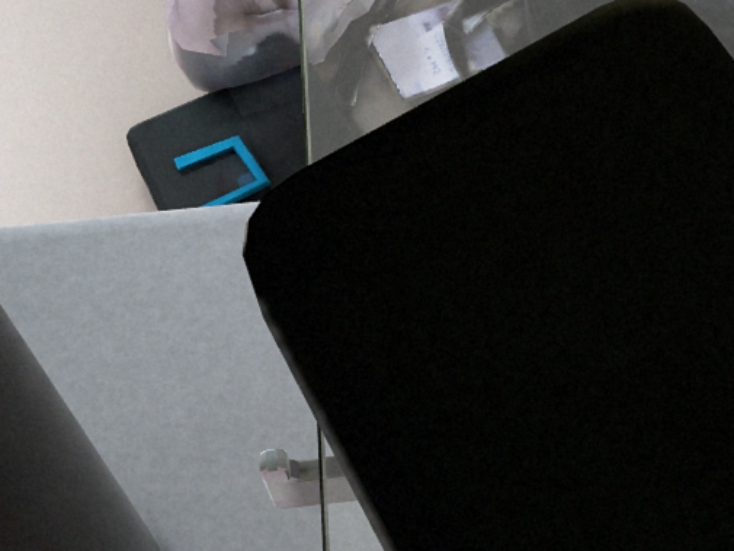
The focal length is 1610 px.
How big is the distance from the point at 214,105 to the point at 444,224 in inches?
40.81

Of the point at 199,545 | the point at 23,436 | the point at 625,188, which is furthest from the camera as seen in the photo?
the point at 199,545

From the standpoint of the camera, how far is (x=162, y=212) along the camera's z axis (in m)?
0.982

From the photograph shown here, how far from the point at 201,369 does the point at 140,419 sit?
0.044 metres

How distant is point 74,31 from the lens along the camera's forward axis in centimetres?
134.8

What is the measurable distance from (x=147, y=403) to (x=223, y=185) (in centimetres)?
33.1

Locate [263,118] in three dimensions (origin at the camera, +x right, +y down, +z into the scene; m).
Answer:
(-0.079, -0.120, 1.242)

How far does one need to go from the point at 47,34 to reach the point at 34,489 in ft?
2.546

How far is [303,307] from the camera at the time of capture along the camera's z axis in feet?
0.738

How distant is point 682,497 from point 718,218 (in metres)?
0.042

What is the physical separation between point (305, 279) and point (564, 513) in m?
0.049

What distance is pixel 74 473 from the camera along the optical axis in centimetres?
68.4

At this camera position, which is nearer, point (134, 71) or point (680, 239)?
point (680, 239)

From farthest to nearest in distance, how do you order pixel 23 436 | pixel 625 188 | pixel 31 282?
pixel 31 282 > pixel 23 436 > pixel 625 188

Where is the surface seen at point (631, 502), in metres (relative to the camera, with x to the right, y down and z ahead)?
(0.034, 0.030, 0.209)

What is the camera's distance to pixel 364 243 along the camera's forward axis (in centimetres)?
22.9

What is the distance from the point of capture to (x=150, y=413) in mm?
917

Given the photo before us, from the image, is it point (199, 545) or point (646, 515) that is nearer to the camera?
point (646, 515)

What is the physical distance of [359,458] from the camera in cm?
21.5

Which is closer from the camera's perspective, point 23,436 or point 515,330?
point 515,330

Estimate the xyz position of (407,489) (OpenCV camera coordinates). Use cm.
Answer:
(0.5, 2.8, 21.2)

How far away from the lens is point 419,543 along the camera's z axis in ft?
0.684

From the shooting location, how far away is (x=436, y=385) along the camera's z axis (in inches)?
8.59
